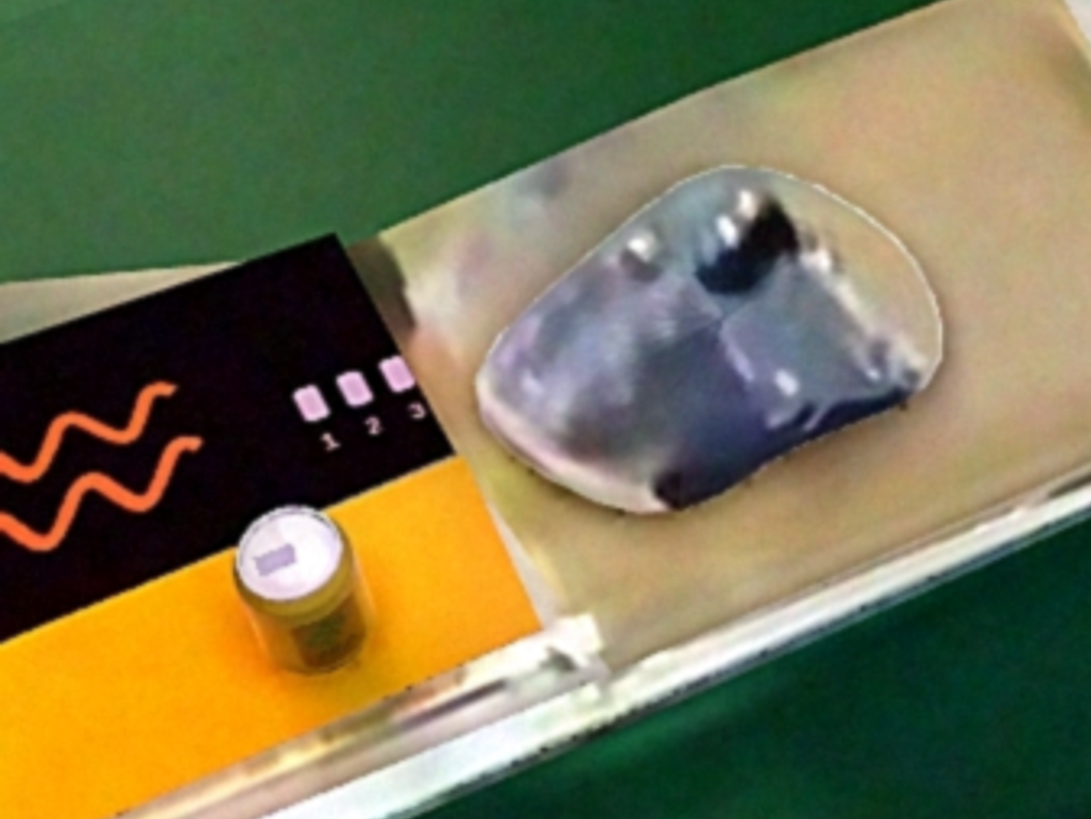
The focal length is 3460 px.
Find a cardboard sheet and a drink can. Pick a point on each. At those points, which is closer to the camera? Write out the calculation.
Cardboard sheet: at (1082, 218), depth ≈ 216.5 cm
Drink can: at (305, 619), depth ≈ 191.9 cm
Comparison: 191.9 < 216.5
Answer: drink can
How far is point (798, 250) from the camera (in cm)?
210.5
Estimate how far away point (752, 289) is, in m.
2.089
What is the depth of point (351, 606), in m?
1.944
